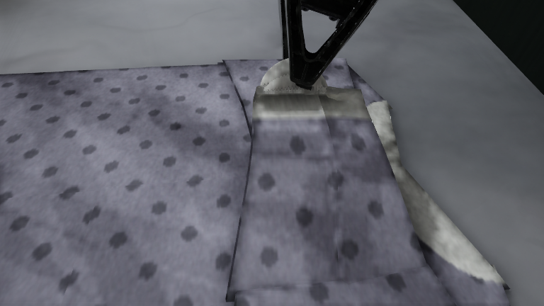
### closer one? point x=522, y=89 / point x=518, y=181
point x=518, y=181

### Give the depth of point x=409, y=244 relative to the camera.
around 146 mm

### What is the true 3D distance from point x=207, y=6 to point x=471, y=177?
around 379 mm

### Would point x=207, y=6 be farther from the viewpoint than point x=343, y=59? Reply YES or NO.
YES

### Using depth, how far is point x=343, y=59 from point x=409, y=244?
around 198 mm

